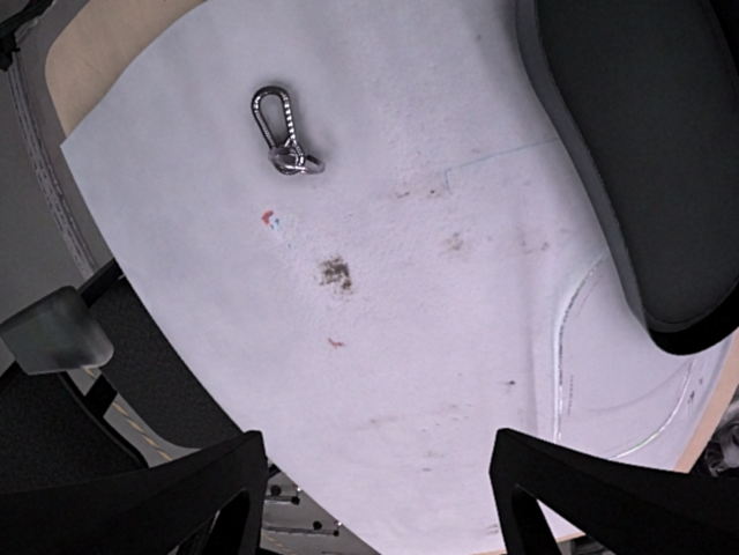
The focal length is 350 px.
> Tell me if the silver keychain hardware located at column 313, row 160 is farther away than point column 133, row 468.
no
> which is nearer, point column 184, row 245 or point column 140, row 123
point column 140, row 123
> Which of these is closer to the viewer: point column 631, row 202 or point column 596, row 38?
point column 596, row 38
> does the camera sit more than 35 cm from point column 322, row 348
no
